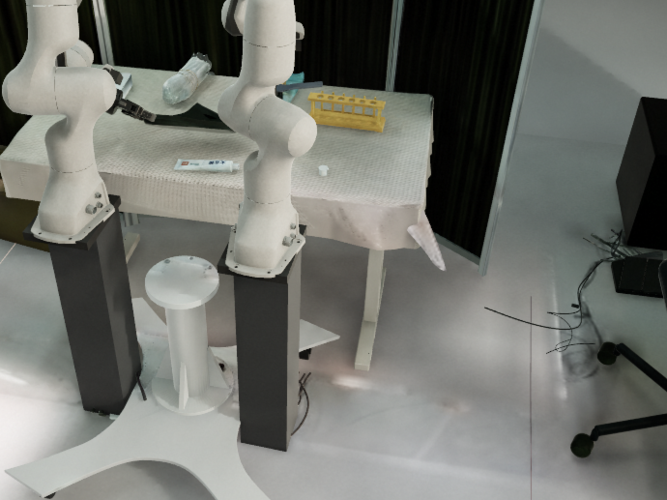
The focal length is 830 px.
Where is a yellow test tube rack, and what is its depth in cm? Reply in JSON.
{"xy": [352, 122], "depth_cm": 251.0}
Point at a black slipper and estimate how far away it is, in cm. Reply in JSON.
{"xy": [188, 122], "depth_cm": 232.8}
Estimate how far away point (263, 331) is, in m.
2.168
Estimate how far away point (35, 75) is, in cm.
188.0
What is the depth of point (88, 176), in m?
2.050
